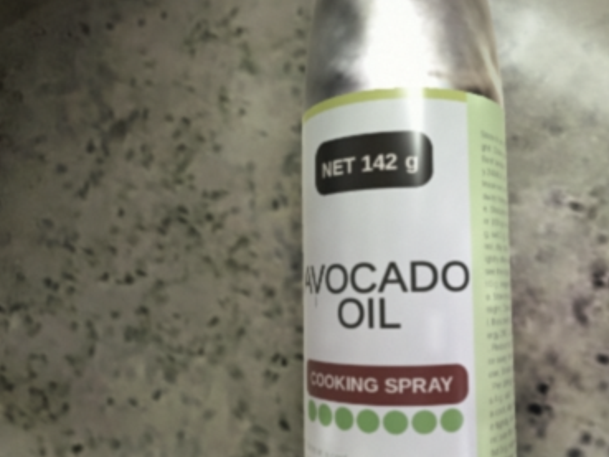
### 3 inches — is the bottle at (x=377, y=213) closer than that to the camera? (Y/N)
N.

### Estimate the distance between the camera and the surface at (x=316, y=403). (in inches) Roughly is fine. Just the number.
5

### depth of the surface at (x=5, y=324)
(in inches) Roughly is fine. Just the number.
8

